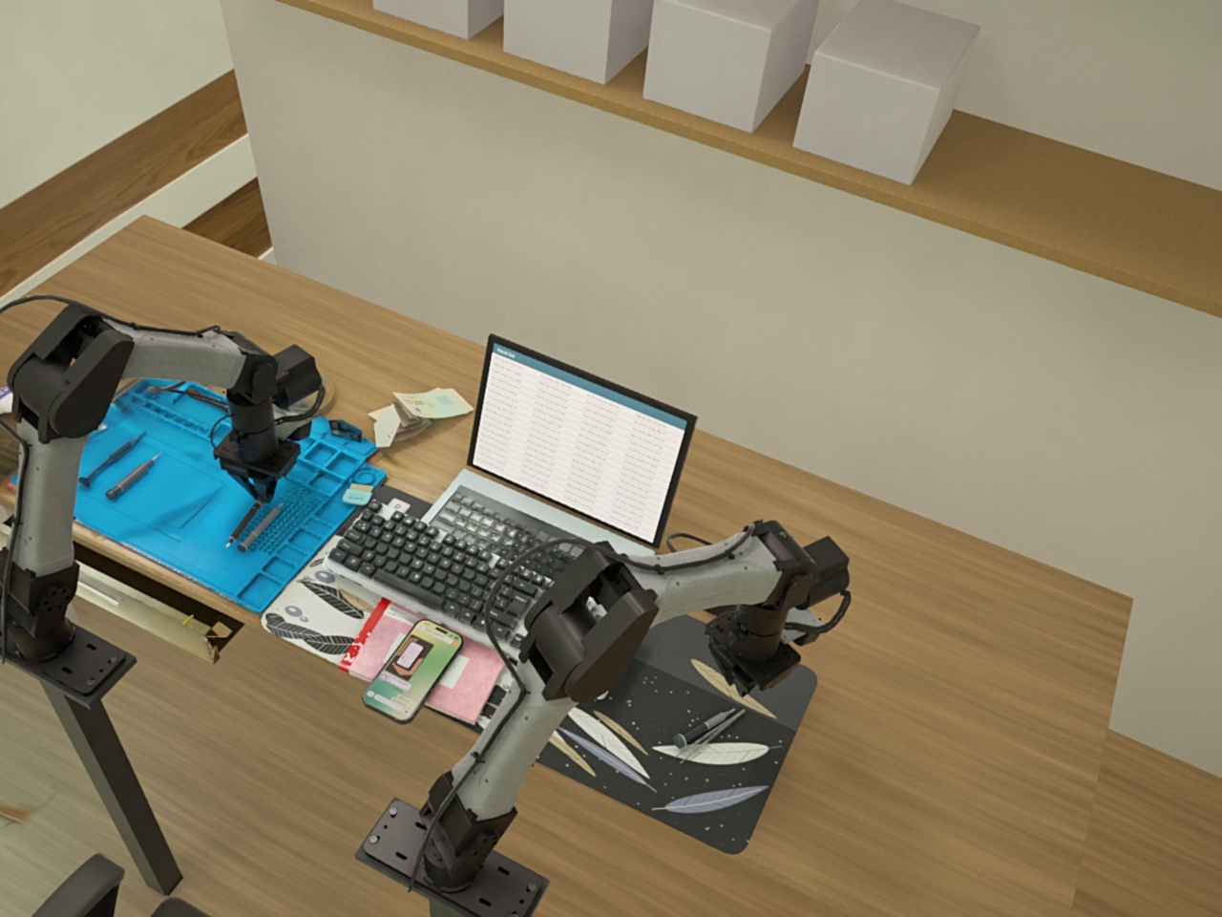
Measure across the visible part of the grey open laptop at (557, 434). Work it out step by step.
Real span ≈ 32.0 cm
Opposite edges: (477, 401), (678, 483)
Apparent span = √((678 − 477)² + (483 − 401)²) = 217 px
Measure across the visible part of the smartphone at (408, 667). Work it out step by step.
Real span ≈ 7.6 cm
Opposite edges: (390, 655), (436, 687)
Apparent span = √((436 − 390)² + (687 − 655)²) = 56 px
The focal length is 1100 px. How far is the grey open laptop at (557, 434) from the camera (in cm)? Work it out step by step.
Distance from the camera = focal length × real span ÷ apparent span = 1100 × 32.0 ÷ 217 = 162.2 cm
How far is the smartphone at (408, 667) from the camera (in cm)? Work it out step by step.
Distance from the camera = focal length × real span ÷ apparent span = 1100 × 7.6 ÷ 56 = 149.3 cm
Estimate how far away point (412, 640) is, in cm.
144.9
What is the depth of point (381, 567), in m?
1.502
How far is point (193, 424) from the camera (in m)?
1.703
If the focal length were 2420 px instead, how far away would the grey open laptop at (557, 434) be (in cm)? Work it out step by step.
Distance from the camera = focal length × real span ÷ apparent span = 2420 × 32.0 ÷ 217 = 356.9 cm
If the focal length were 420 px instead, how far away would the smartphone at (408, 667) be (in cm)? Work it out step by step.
Distance from the camera = focal length × real span ÷ apparent span = 420 × 7.6 ÷ 56 = 57.0 cm
